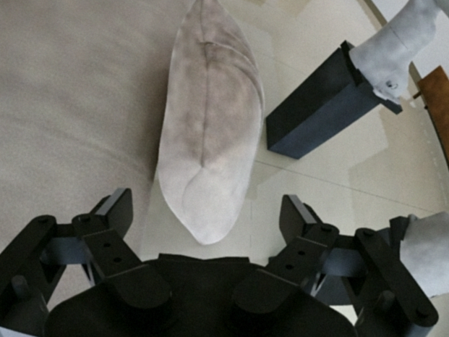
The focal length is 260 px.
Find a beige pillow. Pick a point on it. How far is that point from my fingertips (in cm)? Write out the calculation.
Where the fingertips would meet: at (206, 203), depth ≈ 15.1 cm
Beige pillow: at (194, 146), depth ≈ 19.2 cm
Ahead = object depth − fingertip depth = 19.2 − 15.1 = 4.1 cm
Right of the fingertips ≈ -1.0 cm
Down from the fingertips ≈ -3.4 cm
Distance = √(ahead² + right² + down²) = √(4.1² + (-1.0)² + (-3.4)²) = 5.4 cm
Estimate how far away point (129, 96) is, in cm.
31.3
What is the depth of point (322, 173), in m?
0.965
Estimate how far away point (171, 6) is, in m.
0.437
